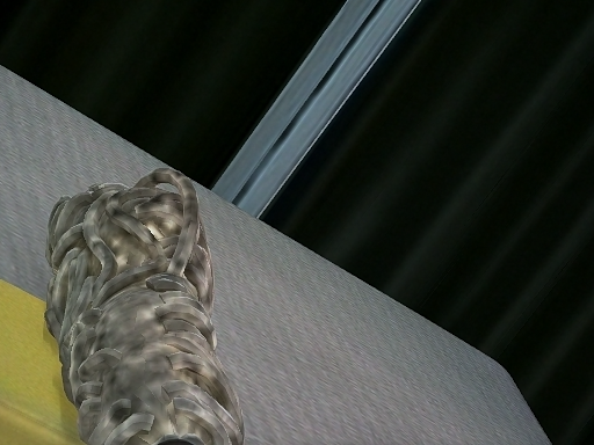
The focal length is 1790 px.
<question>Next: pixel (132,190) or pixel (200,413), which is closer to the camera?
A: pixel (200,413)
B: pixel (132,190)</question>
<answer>A</answer>
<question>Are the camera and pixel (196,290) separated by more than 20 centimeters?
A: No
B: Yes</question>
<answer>B</answer>
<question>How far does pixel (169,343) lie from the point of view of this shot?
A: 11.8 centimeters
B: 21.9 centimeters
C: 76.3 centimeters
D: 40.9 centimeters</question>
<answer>D</answer>
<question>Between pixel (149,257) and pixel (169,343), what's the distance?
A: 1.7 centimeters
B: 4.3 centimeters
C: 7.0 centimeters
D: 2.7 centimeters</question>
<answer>B</answer>
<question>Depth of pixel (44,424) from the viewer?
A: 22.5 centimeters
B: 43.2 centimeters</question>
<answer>B</answer>
